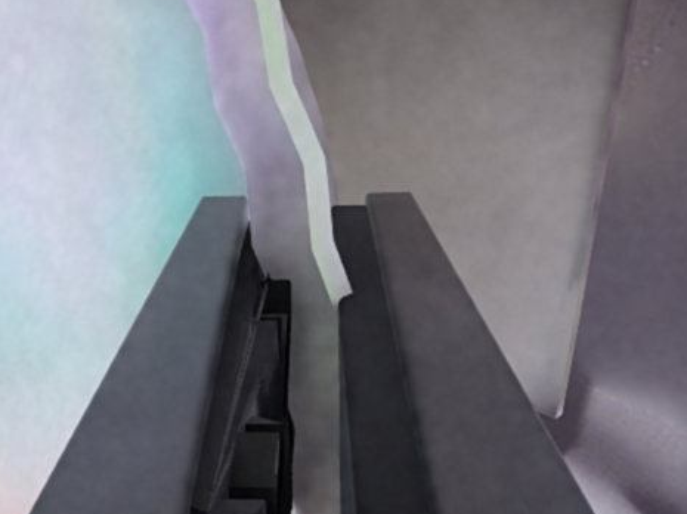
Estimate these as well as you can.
Prompt: Let me know the depth of point 393,92. Report lengths in inches.
Response: Approximately 9.1 inches

Prompt: does point 104,361 sit closer to the lens than point 324,282 does
Response: No

Prompt: How much depth separates point 74,223 from point 460,120, in inches?
Response: Approximately 3.8 inches

Prompt: Depth reading at point 364,110, in inches?
Response: Approximately 9.3 inches

Prompt: How long would a straight line from point 129,30 to point 104,361 be, in inches?
Response: Approximately 1.7 inches

Prompt: Less than 3 inches between the lens and point 129,30?
Response: No

Prompt: How far is point 74,223 away from point 460,120, in inches?
Response: Approximately 4.6 inches

